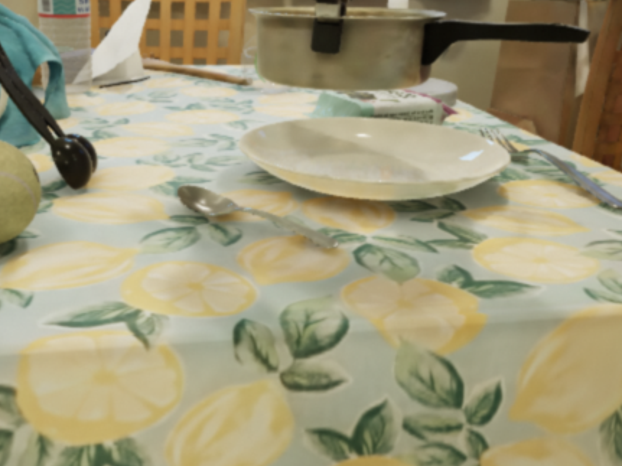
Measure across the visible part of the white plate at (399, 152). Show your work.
Real size ≈ 20.8 cm
Opposite edges: (241, 151), (507, 166)
Size in the image = √((507 - 241)² + (166 - 151)²) = 266 px
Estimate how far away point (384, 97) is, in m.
0.82
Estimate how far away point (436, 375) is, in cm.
43.1
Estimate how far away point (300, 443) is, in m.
0.43
